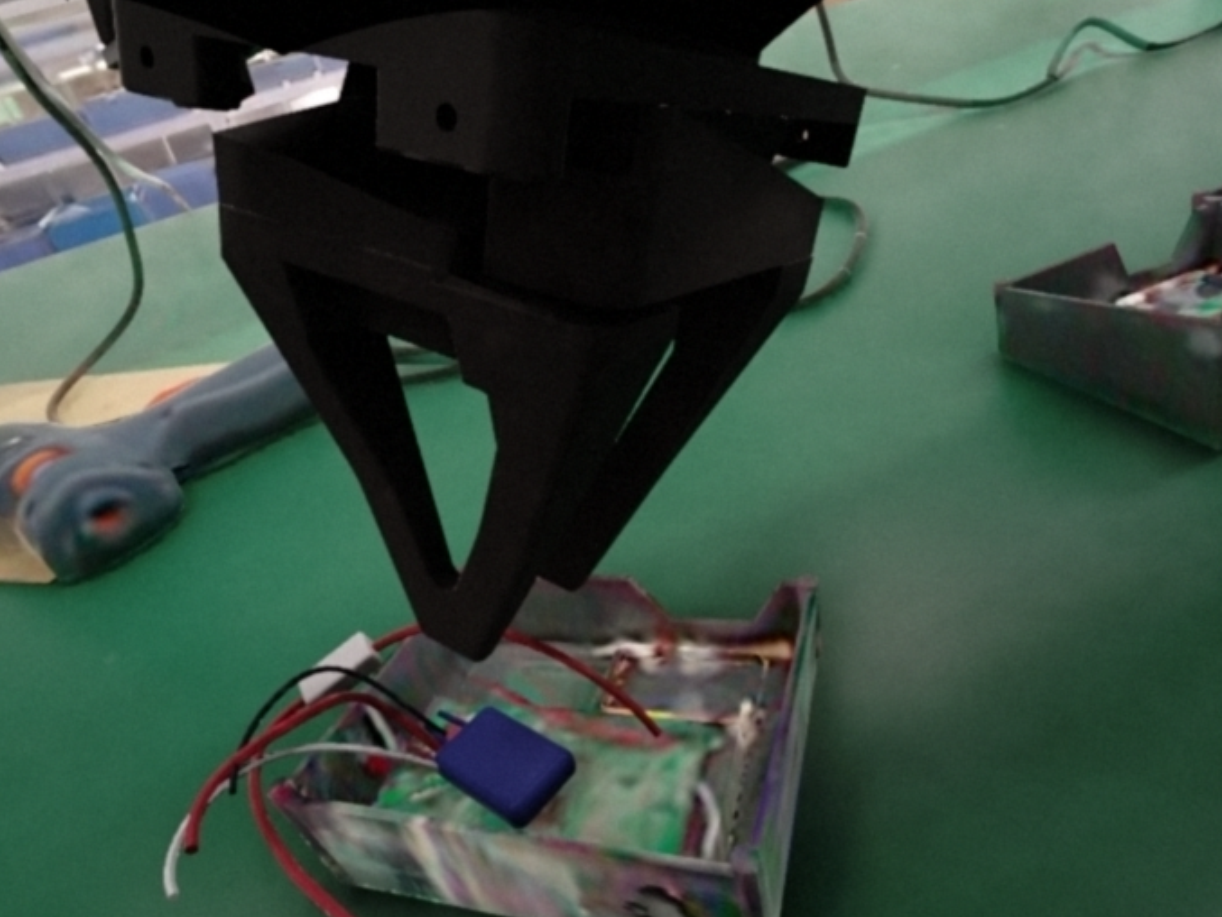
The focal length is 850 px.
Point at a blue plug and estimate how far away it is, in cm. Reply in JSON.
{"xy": [497, 744], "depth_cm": 17.3}
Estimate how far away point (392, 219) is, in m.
0.103
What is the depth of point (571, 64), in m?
0.075
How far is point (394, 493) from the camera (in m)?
0.140
